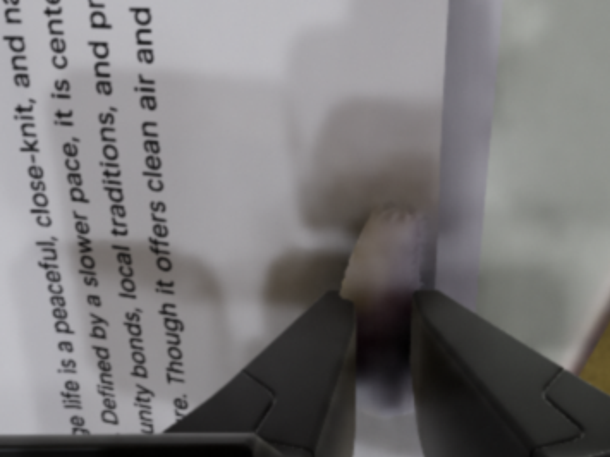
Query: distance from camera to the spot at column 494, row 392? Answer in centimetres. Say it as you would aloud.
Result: Seven centimetres
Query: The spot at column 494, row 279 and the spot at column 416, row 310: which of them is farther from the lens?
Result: The spot at column 494, row 279
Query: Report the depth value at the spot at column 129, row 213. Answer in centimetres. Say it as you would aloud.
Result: Thirteen centimetres
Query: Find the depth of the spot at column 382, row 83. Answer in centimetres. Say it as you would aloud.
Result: Eleven centimetres
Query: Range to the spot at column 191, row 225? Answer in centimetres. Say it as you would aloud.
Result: Thirteen centimetres
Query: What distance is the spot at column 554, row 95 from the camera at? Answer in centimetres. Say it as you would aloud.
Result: Fourteen centimetres
